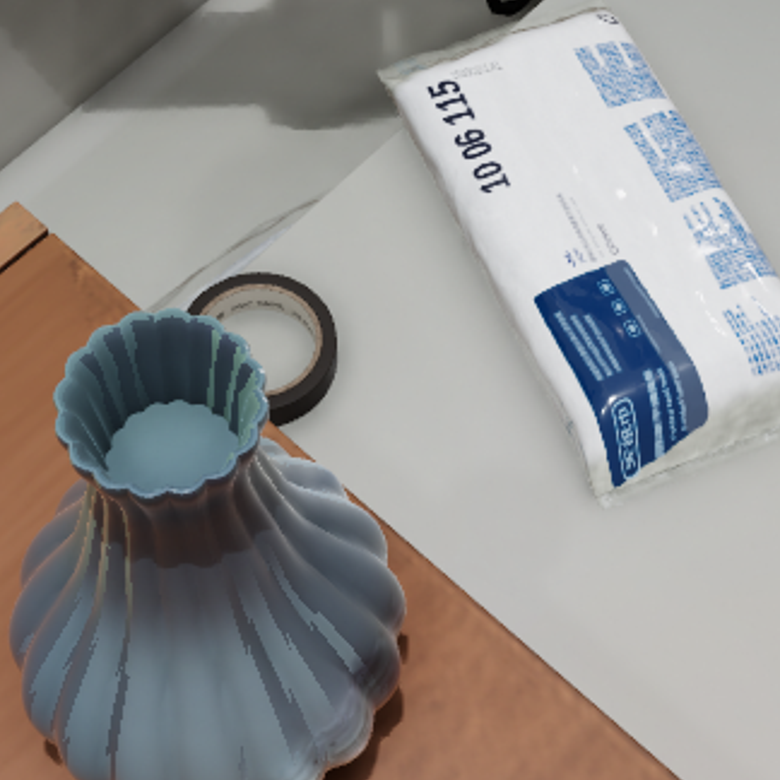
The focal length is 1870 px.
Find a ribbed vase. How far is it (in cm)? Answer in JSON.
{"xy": [232, 629], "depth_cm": 42.9}
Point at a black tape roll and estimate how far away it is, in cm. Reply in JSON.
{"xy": [273, 297], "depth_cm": 73.9}
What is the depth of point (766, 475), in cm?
70.8
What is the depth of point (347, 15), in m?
1.086
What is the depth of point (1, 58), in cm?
97.8
